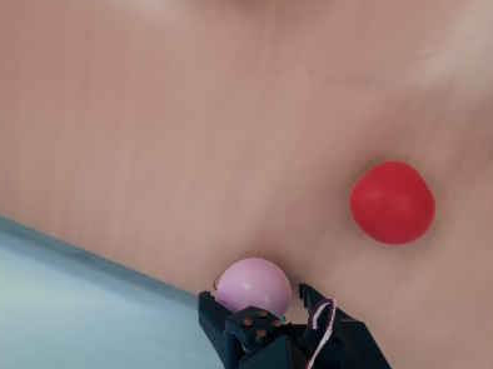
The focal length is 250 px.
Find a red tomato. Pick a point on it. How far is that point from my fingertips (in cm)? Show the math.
Where the fingertips would meet: at (278, 285), depth ≈ 20.2 cm
Red tomato: at (381, 208), depth ≈ 13.6 cm
Forward = object depth - fingertip depth = 13.6 - 20.2 = -6.6 cm
Right of the fingertips ≈ 5.2 cm
Down from the fingertips ≈ -6.7 cm
Total distance = √(forward² + right² + down²) = √((-6.6)² + 5.2² + (-6.7)²) = 10.7 cm
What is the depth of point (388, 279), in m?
0.20
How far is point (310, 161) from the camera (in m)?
0.18
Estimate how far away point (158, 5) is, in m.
0.17
